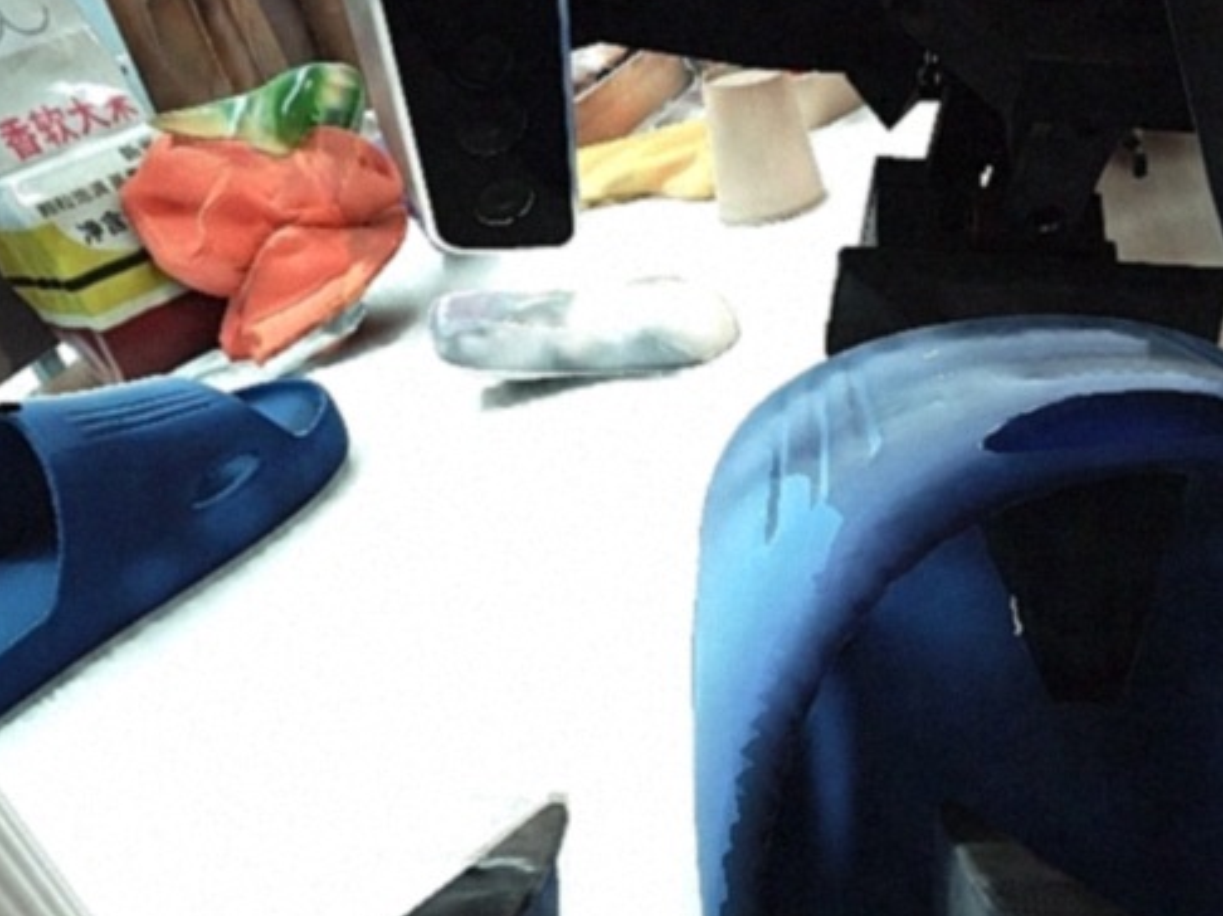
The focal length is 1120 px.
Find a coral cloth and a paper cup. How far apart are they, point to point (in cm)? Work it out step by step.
Coral cloth: pixel (338, 215), depth ≈ 69.9 cm
Paper cup: pixel (751, 152), depth ≈ 68.6 cm
Gap across the image ≈ 26.0 cm
Depth gap = 69.9 - 68.6 = 1.3 cm
Total distance = sqrt(gap across the image^2 + depth gap^2) = sqrt(26.0^2 + 1.3^2) = 26.0 cm
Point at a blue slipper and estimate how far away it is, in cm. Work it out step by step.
Location: (177, 471)
Opposite edges: (29, 397), (168, 601)
Apparent span = sqrt((168 - 29)^2 + (601 - 397)^2) = 247 px
Real span ≈ 9.9 cm
Depth = focal length * real span / apparent span = 1120 * 9.9 / 247 = 44.9 cm
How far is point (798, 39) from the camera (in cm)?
16.3
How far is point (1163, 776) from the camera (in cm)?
14.8
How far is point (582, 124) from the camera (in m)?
0.915
